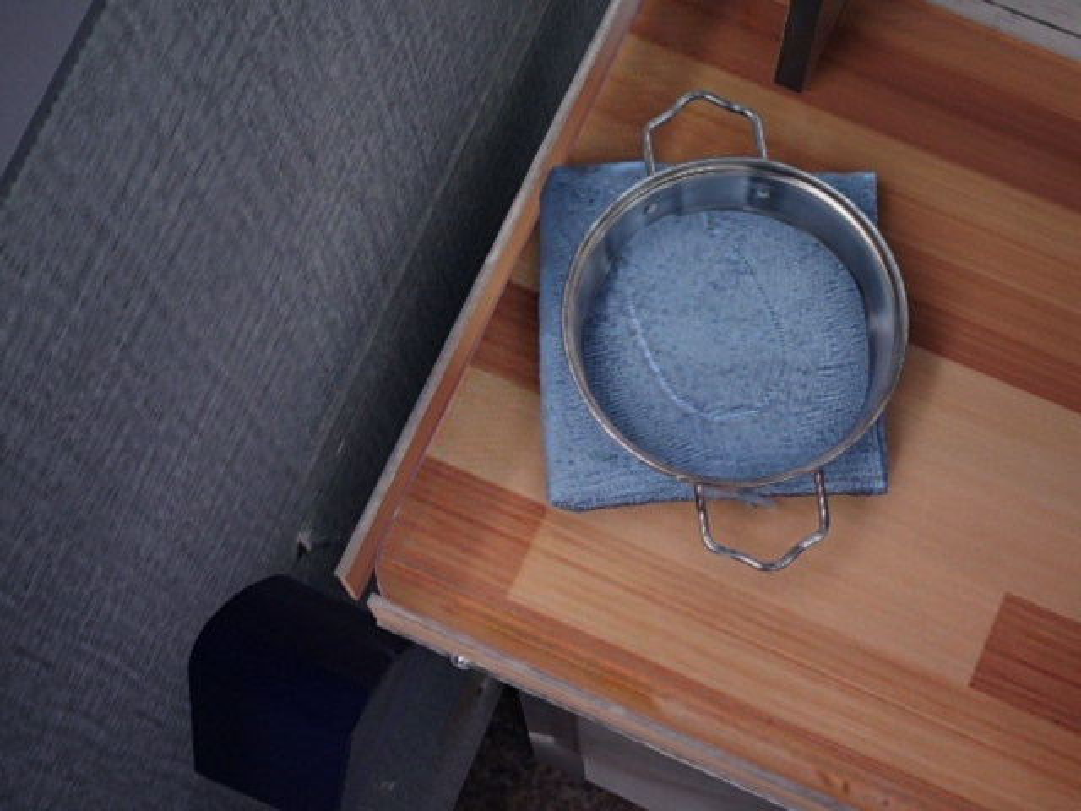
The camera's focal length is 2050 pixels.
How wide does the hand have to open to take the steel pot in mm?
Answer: 99
